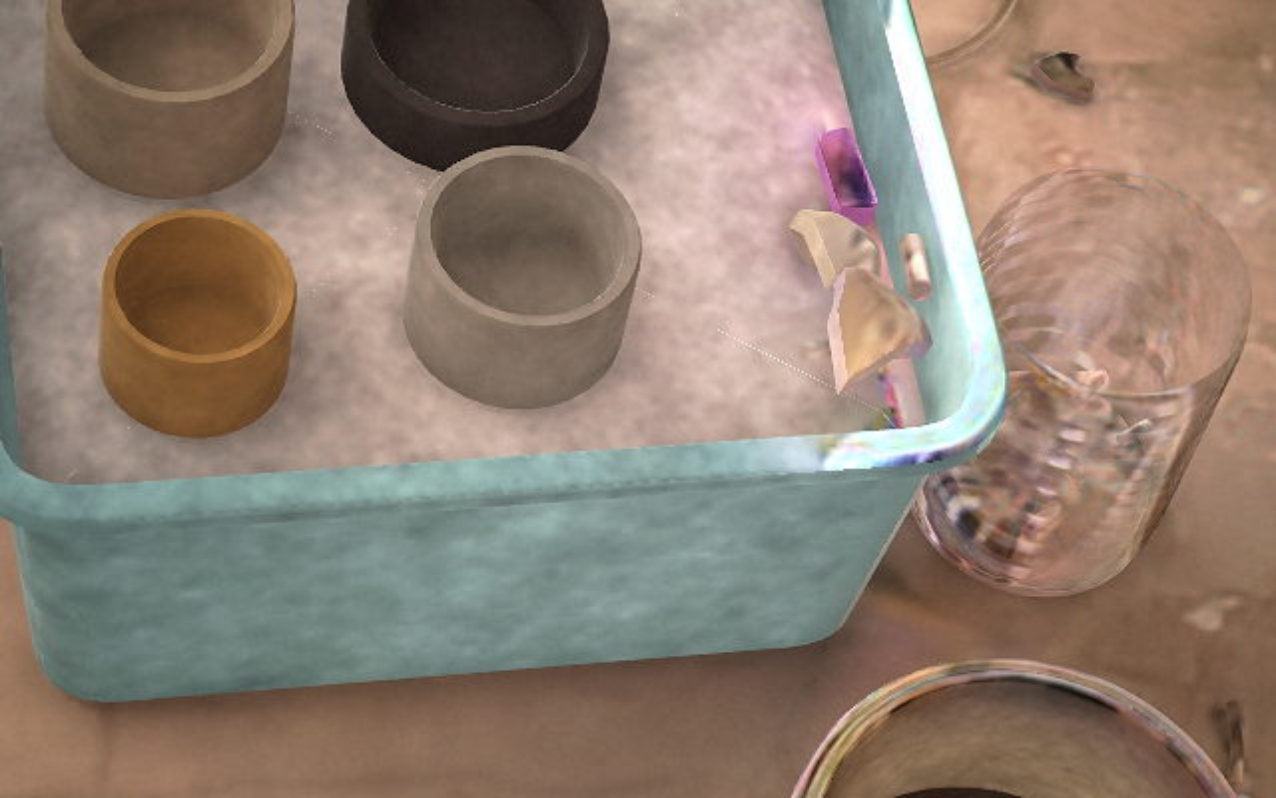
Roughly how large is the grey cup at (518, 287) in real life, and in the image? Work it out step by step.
Physical size: about 8.3 cm
Opposite edges: (495, 406), (546, 150)
Size in pixels = sqrt((546 - 495)^2 + (406 - 150)^2) = 261 px
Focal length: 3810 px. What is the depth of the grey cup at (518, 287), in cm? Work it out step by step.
Distance from the camera = focal length * physical size / size in pixels = 3810 * 8.3 / 261 = 121.2 cm
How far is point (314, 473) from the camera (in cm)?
115.8
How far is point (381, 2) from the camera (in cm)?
128.3
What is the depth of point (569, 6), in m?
1.288
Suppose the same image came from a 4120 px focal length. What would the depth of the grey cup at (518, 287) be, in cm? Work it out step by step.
Distance from the camera = focal length * physical size / size in pixels = 4120 * 8.3 / 261 = 131.0 cm
